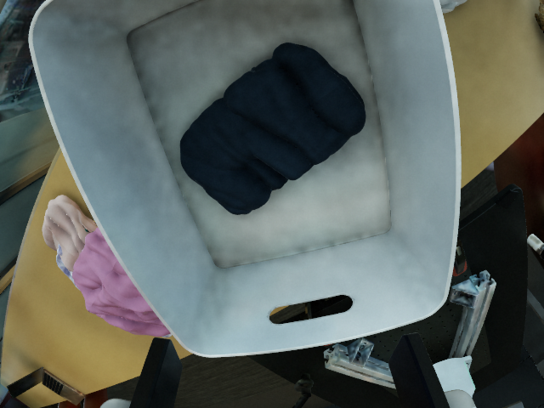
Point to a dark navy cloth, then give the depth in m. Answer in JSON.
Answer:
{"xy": [249, 158], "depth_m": 0.296}

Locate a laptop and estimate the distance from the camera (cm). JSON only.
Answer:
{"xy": [73, 399], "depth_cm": 87.4}

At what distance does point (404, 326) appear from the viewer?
0.450 meters

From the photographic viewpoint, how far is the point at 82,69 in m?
0.193

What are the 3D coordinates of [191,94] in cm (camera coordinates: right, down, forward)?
(-9.5, -12.9, 30.0)

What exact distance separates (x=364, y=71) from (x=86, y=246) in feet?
1.425

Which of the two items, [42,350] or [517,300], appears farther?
[42,350]

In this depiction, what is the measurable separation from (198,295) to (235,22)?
0.332 m

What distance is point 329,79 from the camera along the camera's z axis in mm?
247

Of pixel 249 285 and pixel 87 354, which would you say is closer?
pixel 249 285

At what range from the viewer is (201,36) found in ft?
0.881

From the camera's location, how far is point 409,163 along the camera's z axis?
0.256 metres

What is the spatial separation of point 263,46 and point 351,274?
11.46 inches

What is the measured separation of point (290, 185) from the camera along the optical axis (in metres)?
0.350

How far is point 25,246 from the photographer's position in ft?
1.416

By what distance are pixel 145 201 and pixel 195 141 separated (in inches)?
3.32

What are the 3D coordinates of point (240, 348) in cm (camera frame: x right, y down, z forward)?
(-3.5, 16.1, 27.8)

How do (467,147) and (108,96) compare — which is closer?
(108,96)

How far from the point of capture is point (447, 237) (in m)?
0.208
